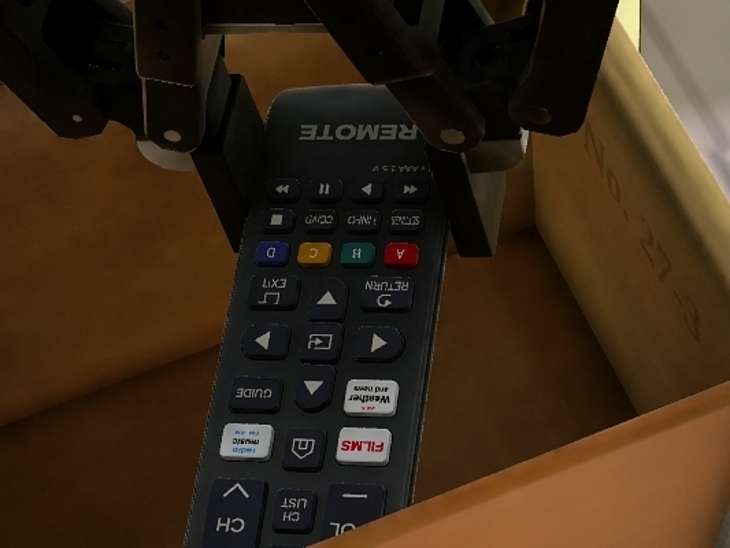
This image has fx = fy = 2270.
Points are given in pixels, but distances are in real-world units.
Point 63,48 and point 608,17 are 12.0 cm apart.
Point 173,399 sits 62.6 cm from the camera.
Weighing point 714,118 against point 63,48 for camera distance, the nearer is point 63,48.
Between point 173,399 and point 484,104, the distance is 22.3 cm.
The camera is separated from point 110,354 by 62.0 cm.
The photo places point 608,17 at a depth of 39.3 cm.
